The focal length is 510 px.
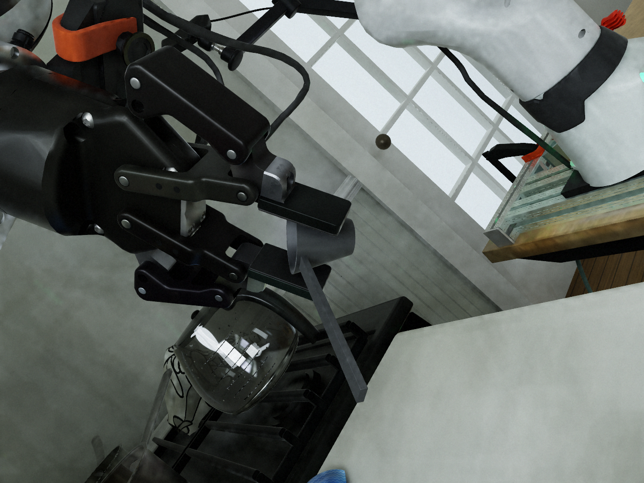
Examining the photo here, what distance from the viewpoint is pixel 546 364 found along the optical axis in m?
0.36

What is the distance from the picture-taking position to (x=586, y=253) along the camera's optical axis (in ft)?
2.50

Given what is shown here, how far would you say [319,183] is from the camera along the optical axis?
63.02 inches

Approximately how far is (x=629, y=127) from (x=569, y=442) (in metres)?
0.42

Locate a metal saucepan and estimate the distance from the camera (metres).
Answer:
[142,463], 0.540 metres

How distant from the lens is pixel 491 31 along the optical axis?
56.4 centimetres

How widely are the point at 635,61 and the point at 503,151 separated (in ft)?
1.12

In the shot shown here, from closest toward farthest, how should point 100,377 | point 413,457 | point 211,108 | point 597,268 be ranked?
1. point 211,108
2. point 413,457
3. point 100,377
4. point 597,268

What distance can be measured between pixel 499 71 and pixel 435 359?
1.137 feet

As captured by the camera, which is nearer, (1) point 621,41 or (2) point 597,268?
(1) point 621,41

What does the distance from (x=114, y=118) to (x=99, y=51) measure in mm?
87

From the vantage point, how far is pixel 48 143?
22.1cm

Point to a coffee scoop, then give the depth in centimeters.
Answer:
(312, 241), 23.3 centimeters

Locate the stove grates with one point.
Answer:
[298,395]

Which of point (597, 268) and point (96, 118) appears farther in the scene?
point (597, 268)

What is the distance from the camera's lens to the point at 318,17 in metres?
1.81

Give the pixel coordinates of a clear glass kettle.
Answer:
(217, 365)

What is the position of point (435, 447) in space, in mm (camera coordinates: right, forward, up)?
(87, 390, -157)

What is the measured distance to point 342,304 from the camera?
1.51m

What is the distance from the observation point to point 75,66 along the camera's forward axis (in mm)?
276

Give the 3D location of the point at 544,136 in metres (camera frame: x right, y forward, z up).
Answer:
(0.392, 0.900, 0.185)
